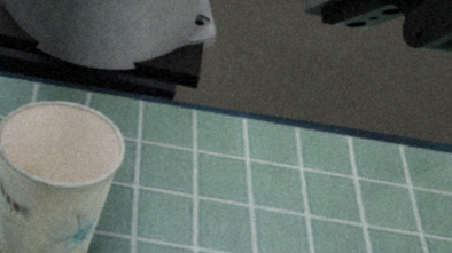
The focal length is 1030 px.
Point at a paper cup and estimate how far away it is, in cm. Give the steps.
Location: (57, 214)
Endpoints: (0, 192), (108, 188)
Apparent span = √((108 − 0)² + (192 − 188)²) = 108 px
Actual span ≈ 6.1 cm
Depth = focal length × actual span ÷ apparent span = 1030 × 6.1 ÷ 108 = 58.2 cm
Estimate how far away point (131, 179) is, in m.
0.67
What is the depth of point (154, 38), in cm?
76.5
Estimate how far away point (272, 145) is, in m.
0.72
